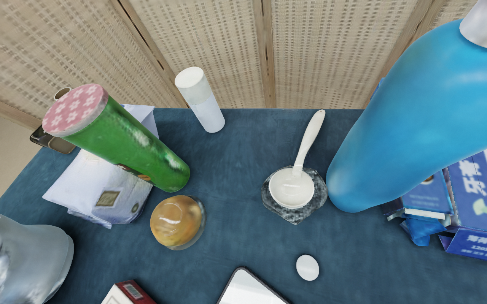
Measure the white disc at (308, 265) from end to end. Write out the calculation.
True size ≈ 2.9 cm
Endpoints: (298, 273), (316, 261)
Apparent size = √((316 − 298)² + (273 − 261)²) = 22 px
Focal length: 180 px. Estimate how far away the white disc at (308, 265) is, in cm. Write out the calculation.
Distance from the camera = focal length × true size / apparent size = 180 × 2.9 / 22 = 23.7 cm
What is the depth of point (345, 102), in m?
0.864
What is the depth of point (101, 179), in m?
0.268
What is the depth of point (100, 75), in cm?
62.3
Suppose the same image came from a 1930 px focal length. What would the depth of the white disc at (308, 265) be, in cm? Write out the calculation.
Distance from the camera = focal length × true size / apparent size = 1930 × 2.9 / 22 = 254.4 cm
